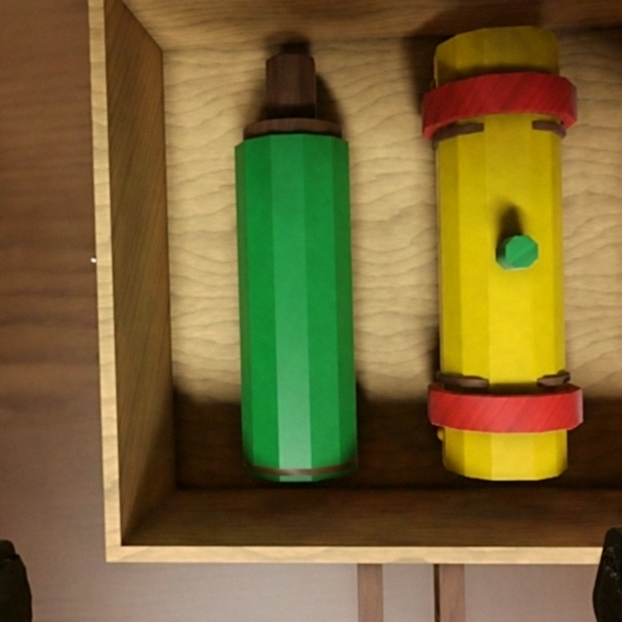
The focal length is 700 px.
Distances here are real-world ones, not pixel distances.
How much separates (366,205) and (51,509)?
0.184 meters

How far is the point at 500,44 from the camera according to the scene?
23.1 cm

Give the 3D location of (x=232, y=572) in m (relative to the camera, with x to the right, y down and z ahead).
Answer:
(-0.033, 0.109, 0.293)

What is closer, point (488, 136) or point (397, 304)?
point (488, 136)

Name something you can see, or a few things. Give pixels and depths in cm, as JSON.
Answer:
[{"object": "ring", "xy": [560, 92], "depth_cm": 22.9}, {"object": "green cylinder", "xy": [283, 194], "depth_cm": 24.1}]

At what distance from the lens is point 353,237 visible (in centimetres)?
28.1

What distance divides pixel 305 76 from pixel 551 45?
0.085 m

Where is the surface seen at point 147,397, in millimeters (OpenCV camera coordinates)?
(-59, 31, 255)

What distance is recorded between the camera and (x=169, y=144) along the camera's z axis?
0.286m

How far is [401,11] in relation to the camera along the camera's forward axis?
25.3 centimetres

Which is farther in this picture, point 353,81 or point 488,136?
point 353,81

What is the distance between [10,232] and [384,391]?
6.72 inches

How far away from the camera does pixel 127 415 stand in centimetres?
23.3

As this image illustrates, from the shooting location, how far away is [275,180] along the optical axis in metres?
0.241

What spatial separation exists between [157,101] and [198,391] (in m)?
0.117

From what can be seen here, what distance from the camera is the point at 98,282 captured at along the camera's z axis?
0.729 ft

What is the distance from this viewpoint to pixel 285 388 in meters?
0.242

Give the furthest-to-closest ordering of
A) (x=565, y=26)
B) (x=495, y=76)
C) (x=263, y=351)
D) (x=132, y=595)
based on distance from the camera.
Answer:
(x=132, y=595) → (x=565, y=26) → (x=263, y=351) → (x=495, y=76)
